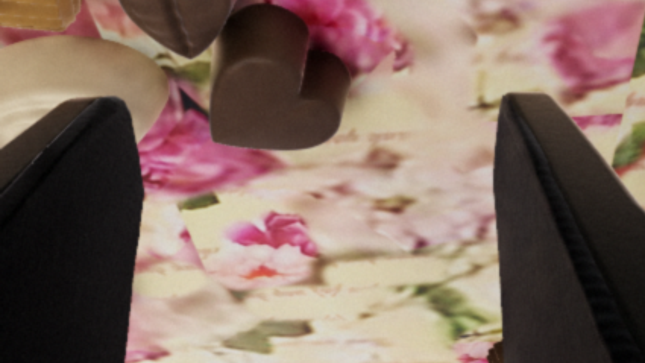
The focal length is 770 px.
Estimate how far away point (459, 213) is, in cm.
18.5
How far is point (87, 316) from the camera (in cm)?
6.9
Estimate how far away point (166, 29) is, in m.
0.13
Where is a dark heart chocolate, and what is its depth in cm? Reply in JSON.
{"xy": [248, 85], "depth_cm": 13.4}
